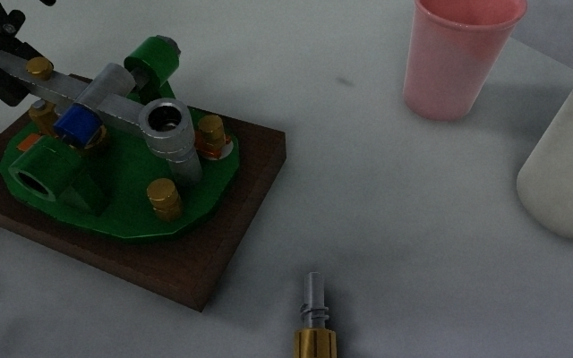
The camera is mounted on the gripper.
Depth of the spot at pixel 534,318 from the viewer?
around 8.4 inches

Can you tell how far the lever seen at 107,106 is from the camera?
around 7.9 inches

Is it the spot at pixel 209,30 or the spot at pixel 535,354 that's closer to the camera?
the spot at pixel 535,354

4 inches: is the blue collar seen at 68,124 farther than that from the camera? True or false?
true

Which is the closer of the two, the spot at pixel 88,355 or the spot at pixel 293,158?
the spot at pixel 88,355

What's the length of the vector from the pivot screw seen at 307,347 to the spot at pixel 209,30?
around 12.3 inches

